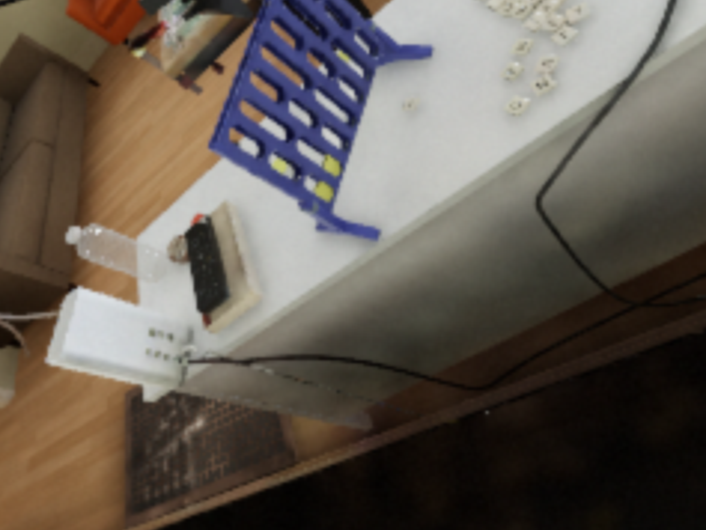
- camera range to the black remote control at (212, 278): 27.9 inches.
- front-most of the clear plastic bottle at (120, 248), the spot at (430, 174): The spot at (430, 174).
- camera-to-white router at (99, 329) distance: 24.8 inches.
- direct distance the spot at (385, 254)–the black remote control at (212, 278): 9.9 inches.
